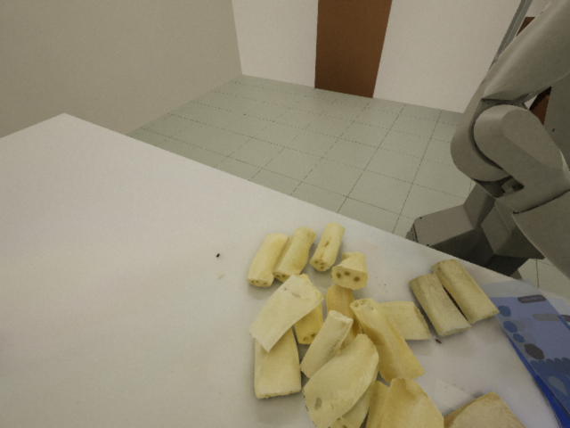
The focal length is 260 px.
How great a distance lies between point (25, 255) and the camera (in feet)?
2.403

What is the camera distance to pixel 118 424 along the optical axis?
460mm

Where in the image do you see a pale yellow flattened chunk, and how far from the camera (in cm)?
[349, 384], 40.8 cm

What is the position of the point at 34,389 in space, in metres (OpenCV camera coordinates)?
(-0.485, 0.338, 0.503)

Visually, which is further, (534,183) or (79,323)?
(79,323)

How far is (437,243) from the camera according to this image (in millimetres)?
1235

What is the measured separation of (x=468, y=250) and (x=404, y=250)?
0.757 m

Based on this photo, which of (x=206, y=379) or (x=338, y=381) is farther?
(x=206, y=379)

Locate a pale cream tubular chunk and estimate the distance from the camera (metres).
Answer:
[329,336], 0.440 metres

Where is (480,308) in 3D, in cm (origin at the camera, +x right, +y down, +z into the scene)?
(40.2, 19.5, 53.5)

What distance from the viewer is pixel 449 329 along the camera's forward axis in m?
0.514

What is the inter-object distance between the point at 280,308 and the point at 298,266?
15.9 cm

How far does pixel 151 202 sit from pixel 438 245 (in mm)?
1246

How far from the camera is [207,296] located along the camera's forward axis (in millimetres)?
625

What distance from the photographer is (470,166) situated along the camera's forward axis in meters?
0.447

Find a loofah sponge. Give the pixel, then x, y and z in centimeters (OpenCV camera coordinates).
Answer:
[270, 316], at (-2.7, 19.0, 48.5)

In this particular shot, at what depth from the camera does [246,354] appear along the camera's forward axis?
53.2 centimetres

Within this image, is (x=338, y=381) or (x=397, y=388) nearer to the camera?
(x=397, y=388)

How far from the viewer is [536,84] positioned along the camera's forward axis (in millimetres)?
424

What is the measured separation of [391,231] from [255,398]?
1.543m
